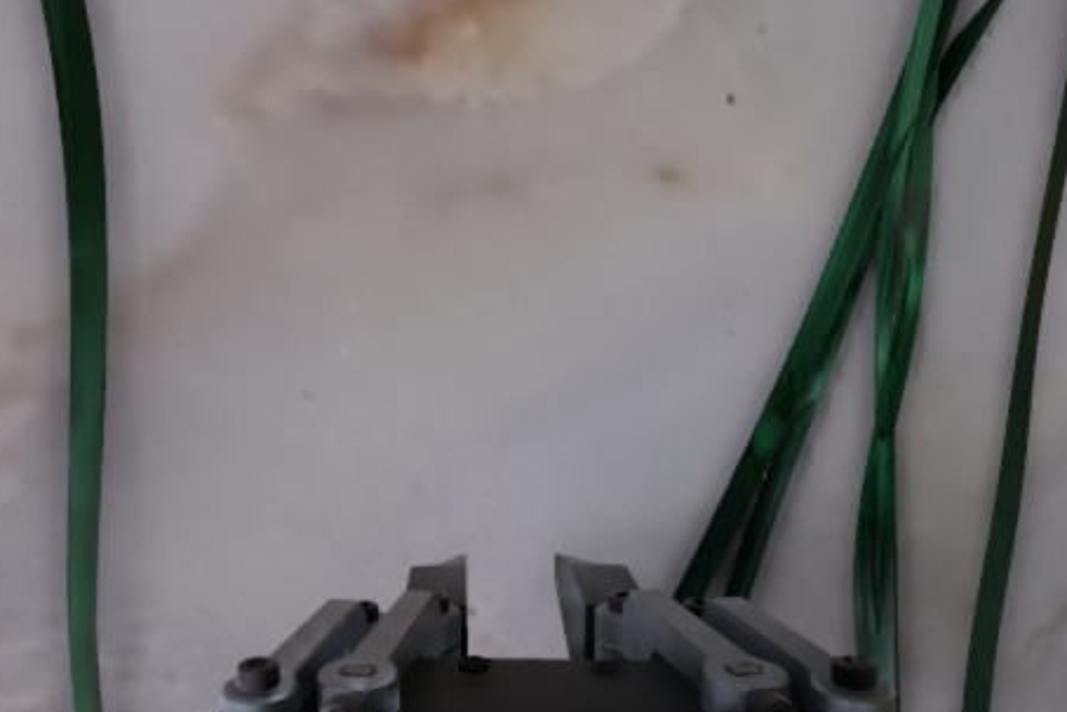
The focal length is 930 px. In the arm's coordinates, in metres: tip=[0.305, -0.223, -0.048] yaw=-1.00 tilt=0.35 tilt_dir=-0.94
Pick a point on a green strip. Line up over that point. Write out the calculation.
Green strip: at (920, 196)
Spot straight below the gripper: (461, 533)
Gap right in the image ≈ 0.154 m
Gap up in the image ≈ 0.097 m
Image right, in the arm's axes = (cos(yaw), sin(yaw)) = (cos(-1.00), sin(-1.00)) = (0.540, -0.841)
Image up, in the arm's axes = (-sin(yaw), cos(yaw)) = (0.841, 0.540)
Move = gap right × image right + gap up × image up = 0.154 × (0.540, -0.841) + 0.097 × (0.841, 0.540) = (0.165, -0.077) m
New position = tip + move = (0.305, -0.223) + (0.165, -0.077) = (0.470, -0.300) m
Length of the move = √(0.165² + (-0.077)²) = 0.182 m
Lined up before moving (within 0.02 m)? 0.182 ≥ 0.02, so no
